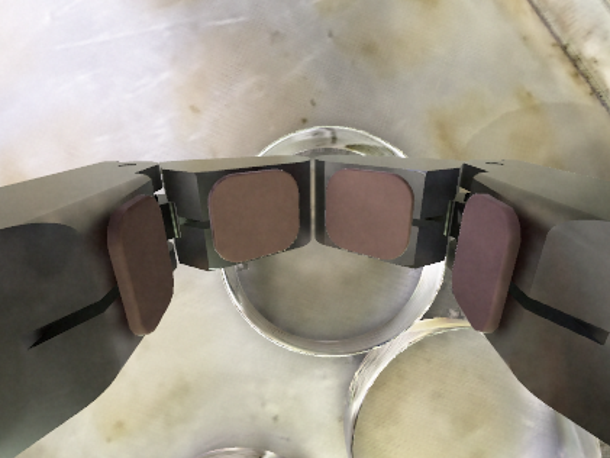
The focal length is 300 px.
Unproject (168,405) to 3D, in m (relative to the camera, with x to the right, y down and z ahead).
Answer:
(-0.079, 0.103, 0.177)

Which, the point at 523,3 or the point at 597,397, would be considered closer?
the point at 597,397

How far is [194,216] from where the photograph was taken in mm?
95

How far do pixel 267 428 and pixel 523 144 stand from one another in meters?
0.238

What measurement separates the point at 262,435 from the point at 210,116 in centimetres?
20.0

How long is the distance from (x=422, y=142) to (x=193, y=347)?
19.3 centimetres

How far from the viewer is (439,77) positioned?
0.200 m

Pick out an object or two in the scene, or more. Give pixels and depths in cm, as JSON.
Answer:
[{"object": "ring mold", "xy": [402, 319], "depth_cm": 16.7}]

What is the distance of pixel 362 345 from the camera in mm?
159

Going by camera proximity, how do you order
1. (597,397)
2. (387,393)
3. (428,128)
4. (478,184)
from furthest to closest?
(428,128), (387,393), (478,184), (597,397)

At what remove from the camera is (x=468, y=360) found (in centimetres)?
17.6

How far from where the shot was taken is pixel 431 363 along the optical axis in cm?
17.6

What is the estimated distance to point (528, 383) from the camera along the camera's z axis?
2.22 inches

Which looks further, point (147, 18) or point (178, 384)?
point (147, 18)

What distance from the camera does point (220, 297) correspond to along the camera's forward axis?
186mm

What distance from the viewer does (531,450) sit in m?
0.168

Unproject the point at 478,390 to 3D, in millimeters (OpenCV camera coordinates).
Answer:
(102, 94, 173)

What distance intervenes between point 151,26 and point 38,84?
0.275ft
